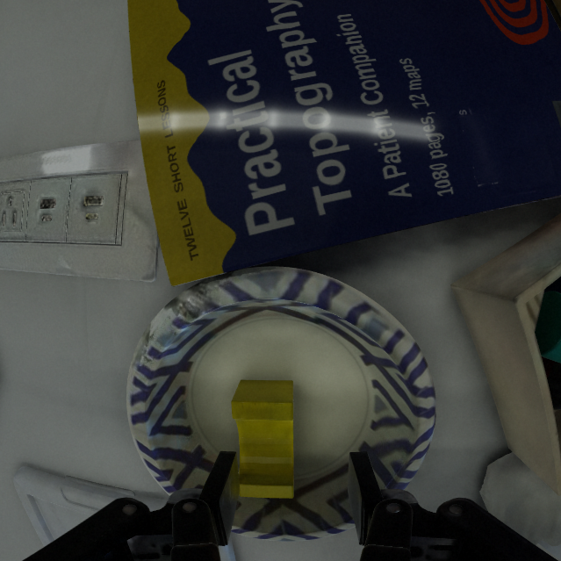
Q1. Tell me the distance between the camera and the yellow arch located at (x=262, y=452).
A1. 16.5 cm

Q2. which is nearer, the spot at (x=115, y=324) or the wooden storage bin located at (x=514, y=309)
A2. The wooden storage bin located at (x=514, y=309)

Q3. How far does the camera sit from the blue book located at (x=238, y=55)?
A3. 12.6 cm

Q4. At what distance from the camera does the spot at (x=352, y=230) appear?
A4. 13.2 cm

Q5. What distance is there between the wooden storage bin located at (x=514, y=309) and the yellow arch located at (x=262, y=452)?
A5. 14.1 cm

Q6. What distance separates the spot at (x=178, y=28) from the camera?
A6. 12.6 cm

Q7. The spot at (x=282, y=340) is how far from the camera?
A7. 17.8 cm

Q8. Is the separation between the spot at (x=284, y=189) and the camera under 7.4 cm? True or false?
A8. False

